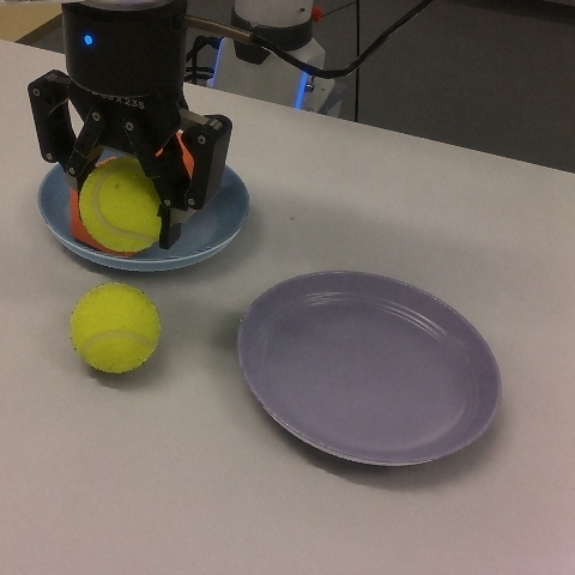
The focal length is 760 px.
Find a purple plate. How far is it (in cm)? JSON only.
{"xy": [433, 401], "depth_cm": 57.4}
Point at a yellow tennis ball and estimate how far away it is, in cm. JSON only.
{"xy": [123, 186], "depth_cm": 50.8}
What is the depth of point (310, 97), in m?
1.183
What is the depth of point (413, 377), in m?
0.591
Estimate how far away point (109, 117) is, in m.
0.493
